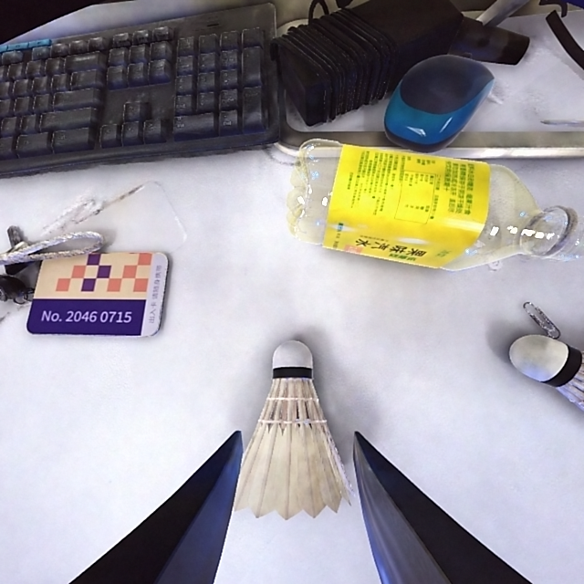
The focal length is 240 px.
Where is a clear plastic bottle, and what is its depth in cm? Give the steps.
Position in the image: (384, 207)
Edge pixels: (429, 267), (445, 157)
Size in the image = sqrt((445 - 429)**2 + (267 - 157)**2) = 111 px
Actual size ~ 6.4 cm
Distance from the camera = focal length * actual size / size in the image = 240 * 6.4 / 111 = 13.8 cm
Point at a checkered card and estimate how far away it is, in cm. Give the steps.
Position in the image: (79, 302)
Edge pixels: (96, 336), (98, 252)
Size in the image = sqrt((98 - 96)**2 + (336 - 252)**2) = 84 px
Actual size ~ 6.7 cm
Distance from the camera = focal length * actual size / size in the image = 240 * 6.7 / 84 = 19.1 cm
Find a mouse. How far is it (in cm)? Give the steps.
Position in the image: (432, 115)
Edge pixels: (401, 145), (469, 53)
Size in the image = sqrt((469 - 401)**2 + (145 - 53)**2) = 114 px
Actual size ~ 8.2 cm
Distance from the camera = focal length * actual size / size in the image = 240 * 8.2 / 114 = 17.3 cm
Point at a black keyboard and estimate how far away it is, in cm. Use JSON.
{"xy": [111, 87], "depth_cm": 20.8}
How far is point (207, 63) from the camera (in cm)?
19.9
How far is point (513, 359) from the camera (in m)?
0.15
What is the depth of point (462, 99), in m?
0.15
